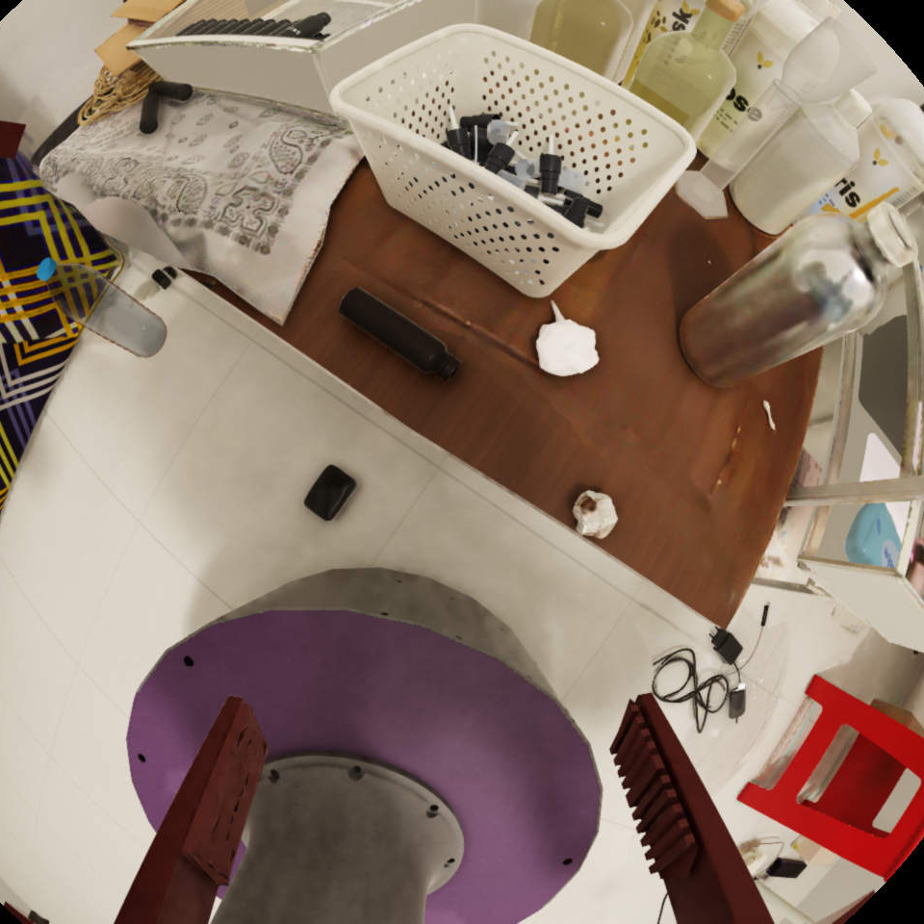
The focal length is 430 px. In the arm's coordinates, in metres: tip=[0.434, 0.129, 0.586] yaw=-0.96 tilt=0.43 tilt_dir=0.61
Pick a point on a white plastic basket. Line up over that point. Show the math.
White plastic basket: at (345, 97)
Where the gripper would land: (434, 543)
Offset right in the image ~ -0.058 m
Offset up in the image ~ 0.306 m
Image right, in the arm's axes = (cos(yaw), sin(yaw)) = (cos(-0.96), sin(-0.96)) = (0.574, -0.819)
Image up, in the arm's axes = (-sin(yaw), cos(yaw)) = (0.819, 0.574)
Move = offset right * image right + offset up * image up = -0.058 * (0.574, -0.819) + 0.306 * (0.819, 0.574) = (0.217, 0.223) m
Target = tip + move = (0.434, 0.129) + (0.217, 0.223) = (0.651, 0.352) m
Distance to move = sqrt(0.217**2 + 0.223**2) = 0.311 m
Lined up already (within 0.02 m)? 0.311 >= 0.02, so no
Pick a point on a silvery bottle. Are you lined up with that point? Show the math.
Silvery bottle: at (798, 315)
Where the gripper would land: (434, 543)
Offset right in the image ~ 0.197 m
Offset up in the image ~ 0.155 m
Image right, in the arm's axes = (cos(yaw), sin(yaw)) = (cos(-0.96), sin(-0.96)) = (0.574, -0.819)
Image up, in the arm's axes = (-sin(yaw), cos(yaw)) = (0.819, 0.574)
Move = offset right * image right + offset up * image up = 0.197 * (0.574, -0.819) + 0.155 * (0.819, 0.574) = (0.240, -0.072) m
Target = tip + move = (0.434, 0.129) + (0.240, -0.072) = (0.674, 0.057) m
Distance to move = sqrt(0.240**2 + (-0.072)**2) = 0.251 m
Lined up (within 0.02 m)? 0.251 >= 0.02, so no
